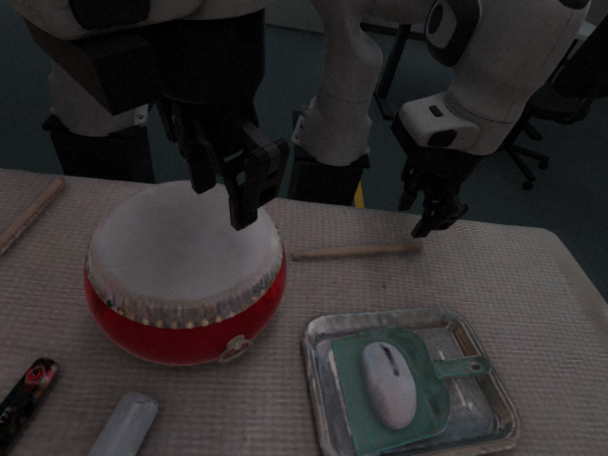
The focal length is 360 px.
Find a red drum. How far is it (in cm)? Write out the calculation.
Position in the image: (208, 276)
Edge pixels: (83, 274), (286, 274)
Size in pixels = 286 − 83 = 203 px
Physical size ≈ 21.6 cm
Depth = focal length × physical size ÷ size in pixels = 360 × 21.6 ÷ 203 = 38.3 cm
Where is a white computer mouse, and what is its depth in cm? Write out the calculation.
Position in the image: (386, 393)
Edge pixels: (365, 392), (412, 377)
Size in pixels = √((412 − 365)² + (392 − 377)²) = 49 px
Physical size ≈ 5.9 cm
Depth = focal length × physical size ÷ size in pixels = 360 × 5.9 ÷ 49 = 43.3 cm
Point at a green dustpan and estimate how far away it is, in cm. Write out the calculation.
Position in the image: (415, 356)
Edge pixels: (343, 398), (490, 365)
Size in pixels = √((490 − 343)² + (398 − 365)²) = 151 px
Physical size ≈ 20.2 cm
Depth = focal length × physical size ÷ size in pixels = 360 × 20.2 ÷ 151 = 48.2 cm
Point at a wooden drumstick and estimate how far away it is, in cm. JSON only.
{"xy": [387, 247], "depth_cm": 62.2}
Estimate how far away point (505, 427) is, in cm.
44.2
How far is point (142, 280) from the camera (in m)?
0.361
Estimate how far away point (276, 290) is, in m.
0.424
